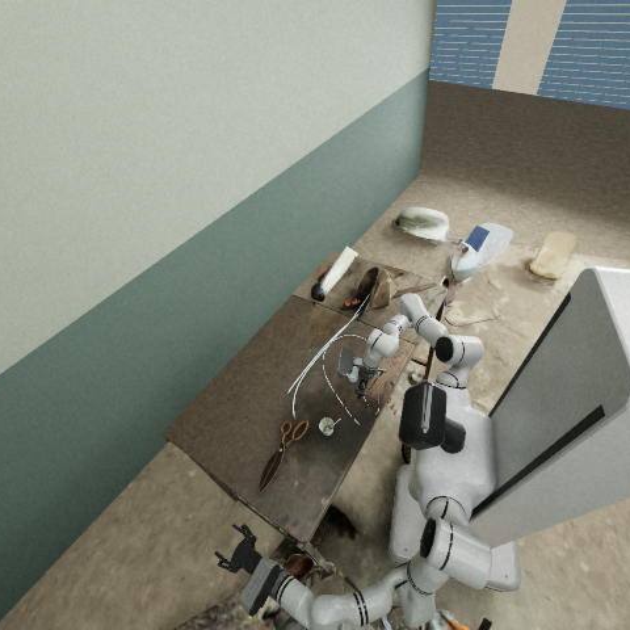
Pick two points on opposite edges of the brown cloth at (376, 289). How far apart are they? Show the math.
True size ~ 21.3 cm
Endpoints: (365, 312), (386, 270)
Size in the image = sqrt((386 - 365)**2 + (312 - 270)**2) = 47 px
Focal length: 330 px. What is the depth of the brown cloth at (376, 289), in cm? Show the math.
Distance from the camera = focal length * true size / size in the image = 330 * 21.3 / 47 = 149.6 cm
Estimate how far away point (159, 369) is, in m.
1.727
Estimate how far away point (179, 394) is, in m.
1.915
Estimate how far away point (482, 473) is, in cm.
74.7
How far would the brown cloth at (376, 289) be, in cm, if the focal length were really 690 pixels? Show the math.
Distance from the camera = focal length * true size / size in the image = 690 * 21.3 / 47 = 312.7 cm
